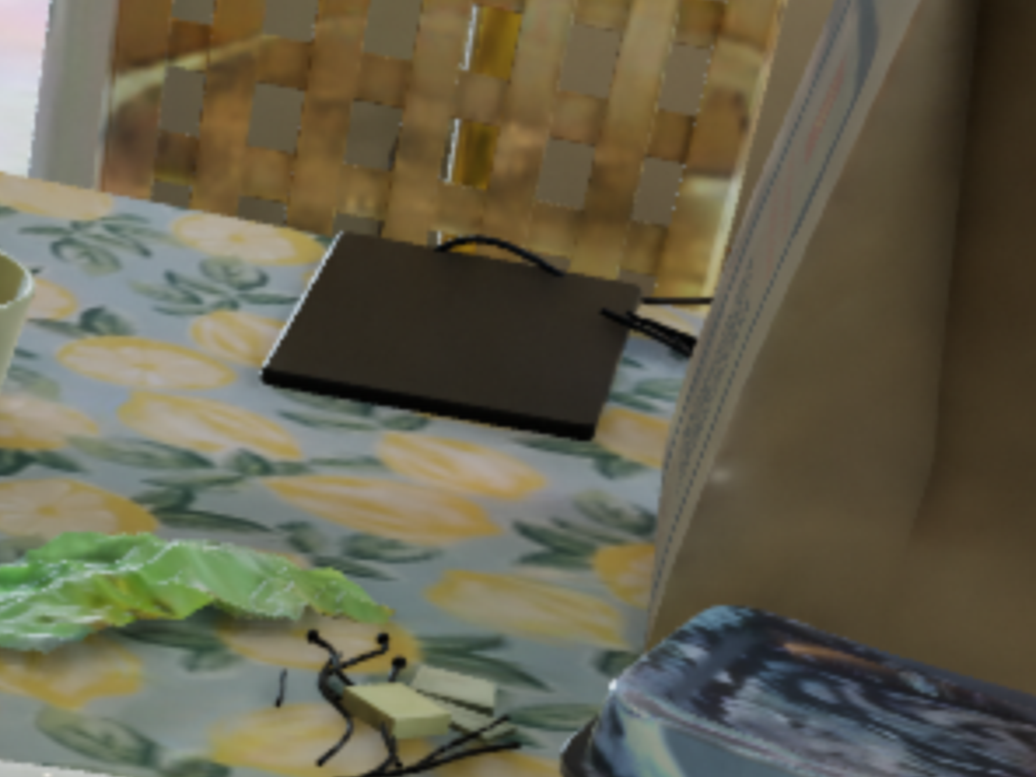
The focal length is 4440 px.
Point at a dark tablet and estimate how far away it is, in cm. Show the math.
Pixel: (372, 330)
Edge pixels: (298, 307), (619, 363)
Apparent size = sqrt((619 - 298)**2 + (363 - 307)**2) = 326 px
True size ~ 14.9 cm
Distance from the camera = focal length * true size / apparent size = 4440 * 14.9 / 326 = 202.9 cm
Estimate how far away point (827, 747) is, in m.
1.460
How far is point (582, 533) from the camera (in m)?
1.813
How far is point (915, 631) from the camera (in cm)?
160.8
